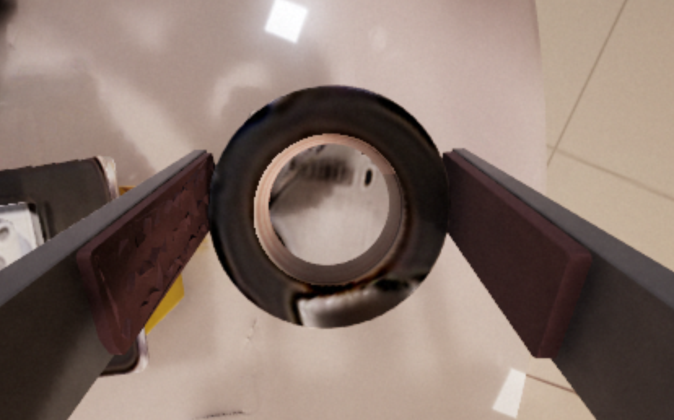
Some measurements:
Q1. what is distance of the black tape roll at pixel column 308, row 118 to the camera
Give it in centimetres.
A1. Looks like 8 centimetres.

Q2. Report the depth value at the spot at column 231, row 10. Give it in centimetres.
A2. It's about 14 centimetres away.

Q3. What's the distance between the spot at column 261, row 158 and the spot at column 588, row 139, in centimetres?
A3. Roughly 111 centimetres in a straight line.

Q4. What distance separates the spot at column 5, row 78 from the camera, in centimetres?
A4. Around 14 centimetres.

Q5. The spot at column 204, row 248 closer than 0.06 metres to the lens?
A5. no

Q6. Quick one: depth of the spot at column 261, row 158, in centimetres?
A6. About 9 centimetres.

